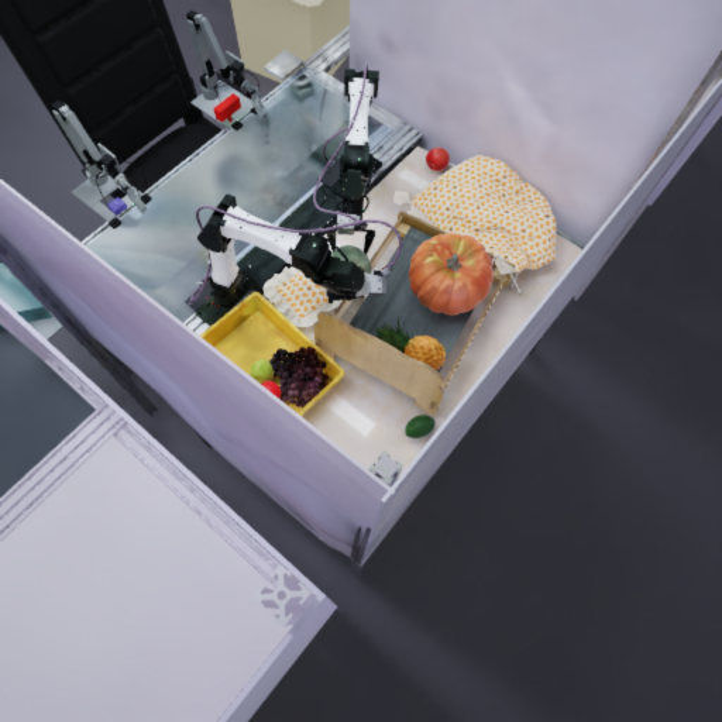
Measured in 3D, the distance from the orange pumpkin at column 443, row 268 to the green oval fruit at column 418, row 430 is 0.4 m.
The range from the camera to the dark purple grapes at column 308, row 381 is 1.6 m.
Relative to the camera, the orange pumpkin at column 443, row 268 sits at a depth of 1.6 m.
Along the camera's viewing axis, the orange patterned blanket at column 460, row 191 is 1.8 m out.
